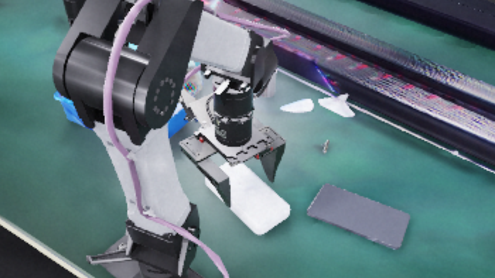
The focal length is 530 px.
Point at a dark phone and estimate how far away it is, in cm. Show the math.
Location: (348, 212)
Endpoints: (314, 198), (404, 232)
Apparent span = sqrt((404 - 314)^2 + (232 - 198)^2) = 96 px
Real span ≈ 16.6 cm
Depth = focal length * real span / apparent span = 530 * 16.6 / 96 = 91.6 cm
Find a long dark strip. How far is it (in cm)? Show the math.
Location: (359, 86)
Endpoints: (387, 116), (403, 82)
Apparent span = sqrt((403 - 387)^2 + (116 - 82)^2) = 38 px
Real span ≈ 7.7 cm
Depth = focal length * real span / apparent span = 530 * 7.7 / 38 = 107.4 cm
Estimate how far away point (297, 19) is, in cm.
115.9
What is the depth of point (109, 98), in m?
0.445
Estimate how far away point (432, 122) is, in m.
1.039
